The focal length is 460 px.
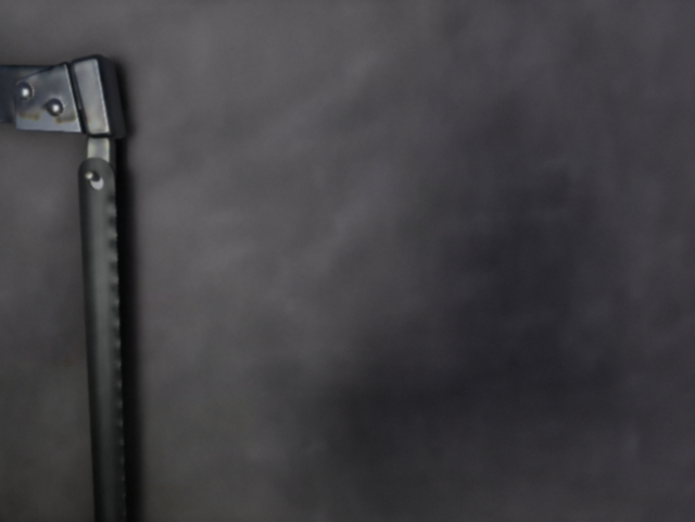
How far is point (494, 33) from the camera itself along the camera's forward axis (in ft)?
0.415

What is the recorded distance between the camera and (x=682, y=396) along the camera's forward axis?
0.153 metres

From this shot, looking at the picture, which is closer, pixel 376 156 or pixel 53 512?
pixel 376 156

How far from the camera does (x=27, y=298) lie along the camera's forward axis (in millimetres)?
142

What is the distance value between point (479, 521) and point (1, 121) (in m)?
0.195

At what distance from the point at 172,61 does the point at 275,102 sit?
0.099ft

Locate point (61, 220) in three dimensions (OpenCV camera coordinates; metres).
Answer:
(-0.085, -0.012, 0.137)

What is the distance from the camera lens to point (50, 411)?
0.495 ft

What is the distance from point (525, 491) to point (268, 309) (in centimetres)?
10.9

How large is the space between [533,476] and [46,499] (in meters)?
0.168

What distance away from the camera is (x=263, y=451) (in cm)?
15.5

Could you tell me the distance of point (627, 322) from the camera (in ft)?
0.481

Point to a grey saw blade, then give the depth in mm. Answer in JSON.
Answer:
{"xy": [114, 499], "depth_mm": 148}

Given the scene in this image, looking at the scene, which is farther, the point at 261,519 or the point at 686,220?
the point at 261,519

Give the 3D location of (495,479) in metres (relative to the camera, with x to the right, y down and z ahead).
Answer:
(0.051, 0.075, 0.159)

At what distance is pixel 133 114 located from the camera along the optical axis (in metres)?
0.130

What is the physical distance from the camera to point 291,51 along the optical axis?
12.7 centimetres
